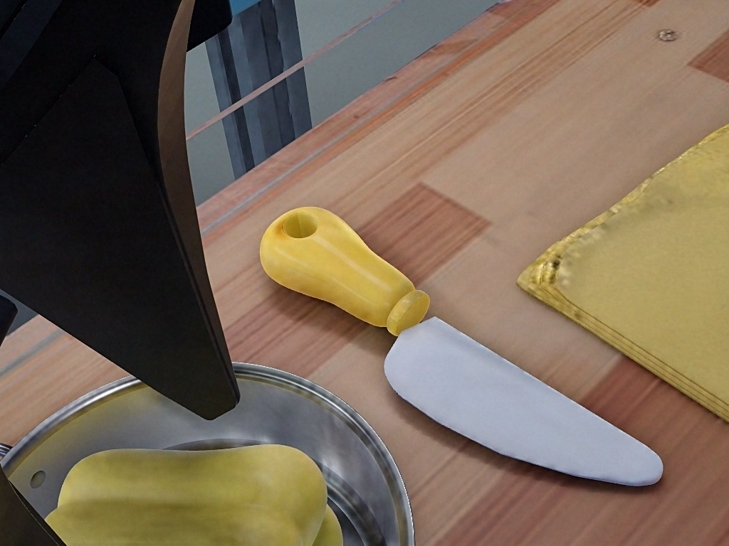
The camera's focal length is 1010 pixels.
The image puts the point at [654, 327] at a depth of 27.6 centimetres.
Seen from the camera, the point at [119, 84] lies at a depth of 15.8 centimetres.
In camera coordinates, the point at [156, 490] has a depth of 20.8 centimetres.
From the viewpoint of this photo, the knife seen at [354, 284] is 28.1 centimetres away.
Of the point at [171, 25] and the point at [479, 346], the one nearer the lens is the point at [171, 25].
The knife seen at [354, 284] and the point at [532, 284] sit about 5.2 centimetres from each other.
